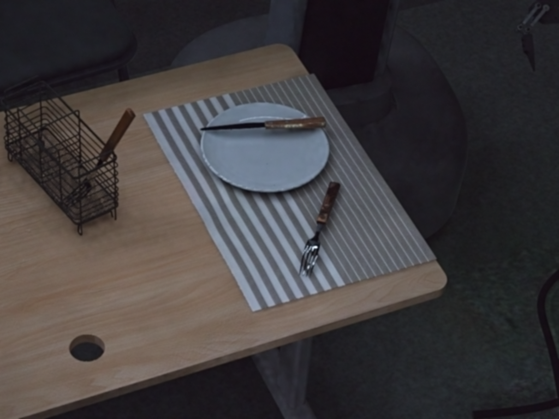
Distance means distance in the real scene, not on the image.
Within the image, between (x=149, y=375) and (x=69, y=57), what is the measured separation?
0.91m

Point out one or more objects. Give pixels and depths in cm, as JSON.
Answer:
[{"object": "dark brown handled fork", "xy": [331, 188], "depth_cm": 284.5}, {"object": "brown wooden handled knife", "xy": [306, 122], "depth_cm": 292.3}, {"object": "black wire cutlery basket", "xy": [41, 146], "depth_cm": 271.2}]

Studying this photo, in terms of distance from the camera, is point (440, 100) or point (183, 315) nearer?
point (183, 315)

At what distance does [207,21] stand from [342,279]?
146.9cm

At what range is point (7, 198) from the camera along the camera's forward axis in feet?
9.21

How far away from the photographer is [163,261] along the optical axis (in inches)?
107.71

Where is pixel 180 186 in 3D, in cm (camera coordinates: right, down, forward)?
(-15.4, -3.5, 284.8)

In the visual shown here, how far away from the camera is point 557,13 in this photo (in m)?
2.94

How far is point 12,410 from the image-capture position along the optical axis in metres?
2.52

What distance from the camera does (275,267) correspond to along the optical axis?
273.8 centimetres

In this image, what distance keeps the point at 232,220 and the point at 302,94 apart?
0.32m

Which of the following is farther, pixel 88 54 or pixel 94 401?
pixel 88 54

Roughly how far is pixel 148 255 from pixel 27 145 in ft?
0.92

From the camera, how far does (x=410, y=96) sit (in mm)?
3533

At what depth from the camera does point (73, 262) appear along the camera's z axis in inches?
107.19

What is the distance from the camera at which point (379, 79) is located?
344.7 centimetres

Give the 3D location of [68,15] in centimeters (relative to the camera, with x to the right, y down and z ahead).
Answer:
(-38.9, -35.9, 337.7)

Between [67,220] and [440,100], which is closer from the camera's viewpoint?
[67,220]
